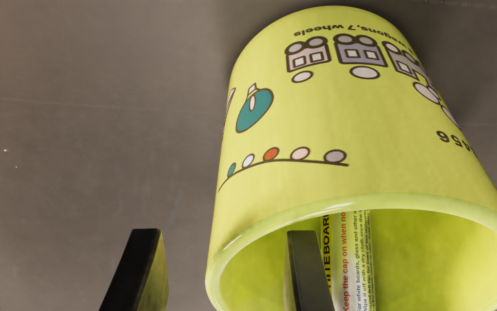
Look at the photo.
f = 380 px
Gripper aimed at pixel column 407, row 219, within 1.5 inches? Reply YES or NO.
NO.
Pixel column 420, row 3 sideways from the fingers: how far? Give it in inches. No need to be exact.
Right 3 inches.
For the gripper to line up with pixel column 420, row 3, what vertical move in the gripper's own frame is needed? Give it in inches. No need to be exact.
Up 2 inches.
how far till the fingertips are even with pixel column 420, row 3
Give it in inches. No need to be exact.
3 inches.
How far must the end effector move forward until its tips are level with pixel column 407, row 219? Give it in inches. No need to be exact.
2 inches.
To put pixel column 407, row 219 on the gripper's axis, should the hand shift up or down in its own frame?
Down.
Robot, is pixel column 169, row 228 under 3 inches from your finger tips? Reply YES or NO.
NO.
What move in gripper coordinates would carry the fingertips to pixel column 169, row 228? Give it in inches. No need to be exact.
Left 2 inches, down 4 inches, forward 5 inches.
